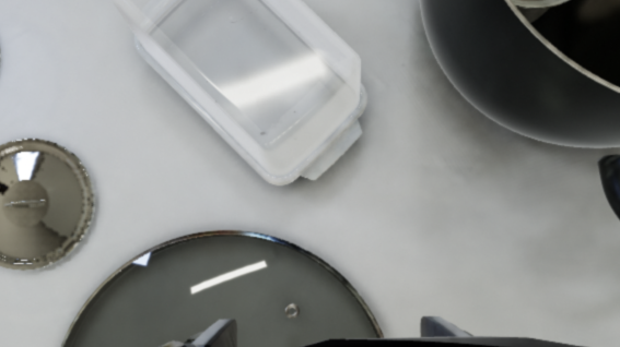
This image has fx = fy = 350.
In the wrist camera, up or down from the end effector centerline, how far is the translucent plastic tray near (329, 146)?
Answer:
Up 4.1 inches
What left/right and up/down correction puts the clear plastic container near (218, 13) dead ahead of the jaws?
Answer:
Left 2.3 inches, up 6.5 inches
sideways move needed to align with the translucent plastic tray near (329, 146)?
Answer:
Right 0.2 inches
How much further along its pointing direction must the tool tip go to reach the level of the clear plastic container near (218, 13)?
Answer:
1.5 inches
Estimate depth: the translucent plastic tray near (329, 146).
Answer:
9.9 inches
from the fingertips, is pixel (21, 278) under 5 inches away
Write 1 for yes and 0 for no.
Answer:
0
